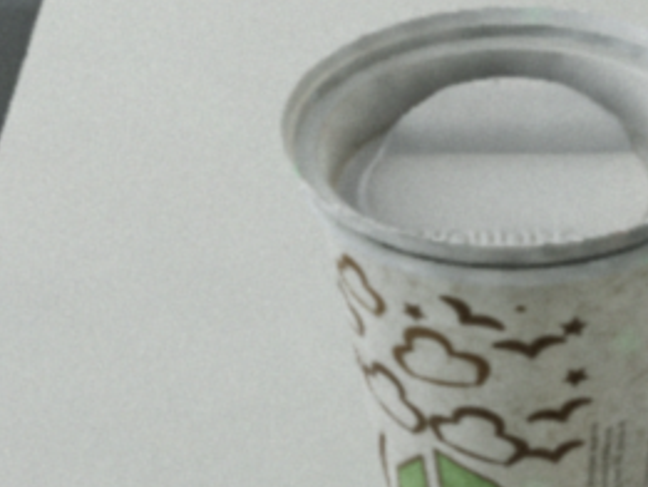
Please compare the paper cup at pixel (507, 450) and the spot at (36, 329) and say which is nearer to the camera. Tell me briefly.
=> The paper cup at pixel (507, 450) is closer to the camera.
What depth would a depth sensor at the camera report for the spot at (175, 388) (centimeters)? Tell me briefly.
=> It's 53.6cm away.
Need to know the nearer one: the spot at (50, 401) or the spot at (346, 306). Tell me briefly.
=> The closer one is the spot at (346, 306).
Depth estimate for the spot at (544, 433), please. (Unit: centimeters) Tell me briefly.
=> It's about 40.5cm away.
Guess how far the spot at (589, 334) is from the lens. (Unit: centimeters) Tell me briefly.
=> I'd estimate 38.8cm.
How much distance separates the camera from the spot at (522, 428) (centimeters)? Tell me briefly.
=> Estimated at 40.4cm.
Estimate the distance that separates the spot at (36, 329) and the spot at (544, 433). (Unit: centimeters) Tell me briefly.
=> 20.4cm
